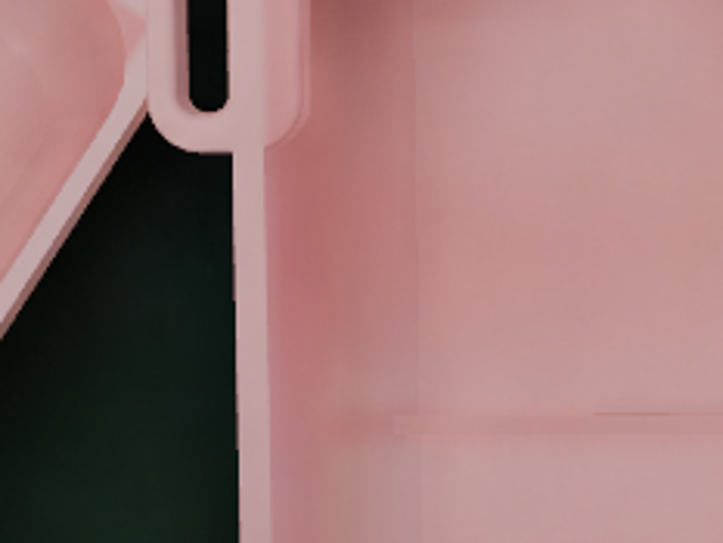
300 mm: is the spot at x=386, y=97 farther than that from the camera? no
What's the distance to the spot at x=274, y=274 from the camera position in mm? 120
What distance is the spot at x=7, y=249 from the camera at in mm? 130
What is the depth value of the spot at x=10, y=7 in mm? 129
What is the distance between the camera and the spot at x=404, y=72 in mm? 126
